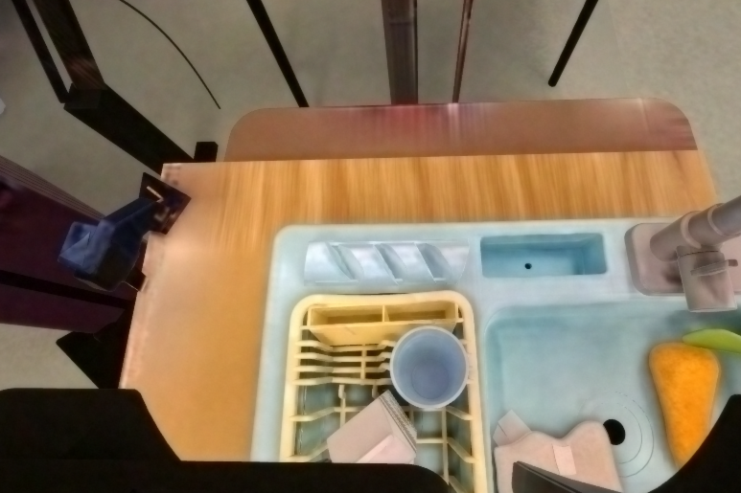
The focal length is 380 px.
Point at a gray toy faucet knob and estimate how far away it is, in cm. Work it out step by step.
Location: (698, 272)
Opposite edges: (707, 252), (707, 311)
Apparent size = 311 − 252 = 59 px
Real size ≈ 3.7 cm
Depth = focal length × real size ÷ apparent size = 380 × 3.7 ÷ 59 = 23.8 cm
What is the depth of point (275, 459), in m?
0.255
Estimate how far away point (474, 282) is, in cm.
28.7
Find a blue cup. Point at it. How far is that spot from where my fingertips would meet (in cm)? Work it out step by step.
Where the fingertips would meet: at (422, 470), depth ≈ 14.1 cm
Blue cup: at (441, 363), depth ≈ 29.4 cm
Forward = object depth − fingertip depth = 29.4 − 14.1 = 15.3 cm
Right of the fingertips ≈ 2.1 cm
Down from the fingertips ≈ 1.2 cm
Distance = √(forward² + right² + down²) = √(15.3² + 2.1² + 1.2²) = 15.5 cm
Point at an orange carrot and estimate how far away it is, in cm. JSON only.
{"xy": [683, 411], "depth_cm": 27.9}
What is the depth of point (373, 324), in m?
0.273
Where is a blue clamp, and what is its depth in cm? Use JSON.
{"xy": [110, 249], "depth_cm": 32.2}
